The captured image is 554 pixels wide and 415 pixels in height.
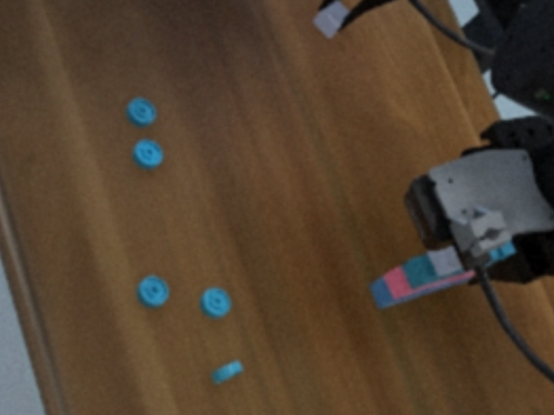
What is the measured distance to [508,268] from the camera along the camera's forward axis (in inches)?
21.71

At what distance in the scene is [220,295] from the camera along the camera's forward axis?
60.5 cm

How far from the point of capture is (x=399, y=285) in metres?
0.650

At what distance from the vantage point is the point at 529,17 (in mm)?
460

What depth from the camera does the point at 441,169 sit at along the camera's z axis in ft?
1.671

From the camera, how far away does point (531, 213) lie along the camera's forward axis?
510 millimetres

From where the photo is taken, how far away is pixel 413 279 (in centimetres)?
63.9

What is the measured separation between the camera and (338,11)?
74.3 cm

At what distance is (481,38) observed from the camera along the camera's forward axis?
0.946 m
